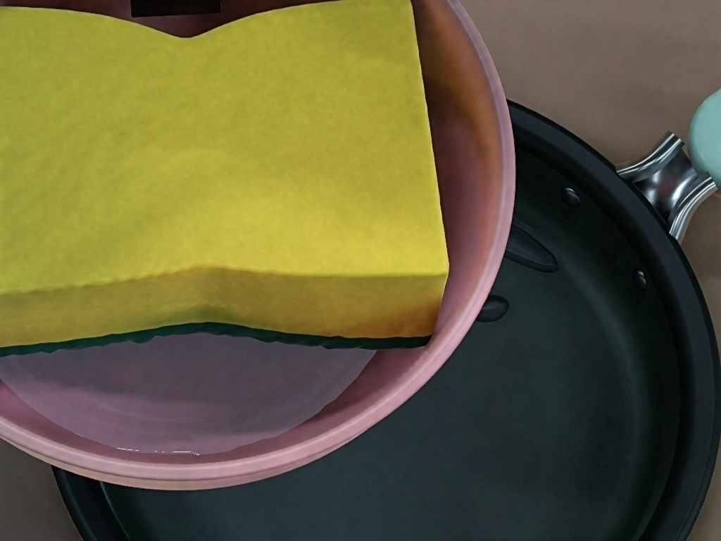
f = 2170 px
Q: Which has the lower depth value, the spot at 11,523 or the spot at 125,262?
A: spot at 125,262
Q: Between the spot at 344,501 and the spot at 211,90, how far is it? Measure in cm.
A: 14.1
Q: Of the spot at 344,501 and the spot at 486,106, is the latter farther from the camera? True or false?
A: false
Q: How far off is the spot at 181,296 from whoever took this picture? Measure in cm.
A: 42.2
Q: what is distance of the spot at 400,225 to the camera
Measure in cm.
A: 42.4
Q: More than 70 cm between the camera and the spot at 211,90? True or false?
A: false
